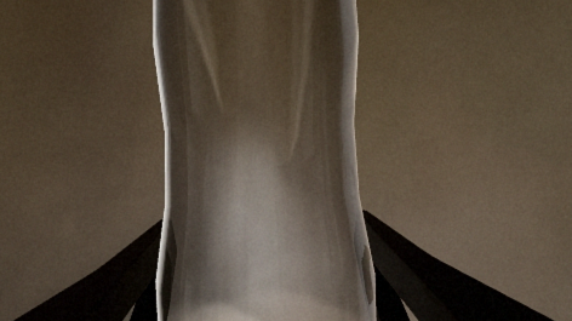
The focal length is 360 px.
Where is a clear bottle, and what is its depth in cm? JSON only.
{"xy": [253, 208], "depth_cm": 7.7}
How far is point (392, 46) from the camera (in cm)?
20.6
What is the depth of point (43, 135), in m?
0.134
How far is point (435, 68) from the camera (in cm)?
19.5
